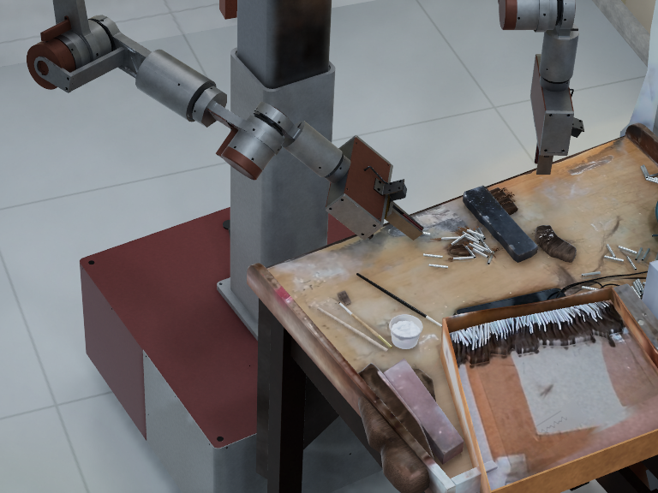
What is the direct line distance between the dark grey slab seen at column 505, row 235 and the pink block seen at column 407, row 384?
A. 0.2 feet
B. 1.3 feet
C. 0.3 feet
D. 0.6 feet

B. 1.3 feet

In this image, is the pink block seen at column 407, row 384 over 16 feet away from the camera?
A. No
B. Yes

A. No

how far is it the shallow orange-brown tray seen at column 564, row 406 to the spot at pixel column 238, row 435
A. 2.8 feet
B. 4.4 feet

A. 2.8 feet

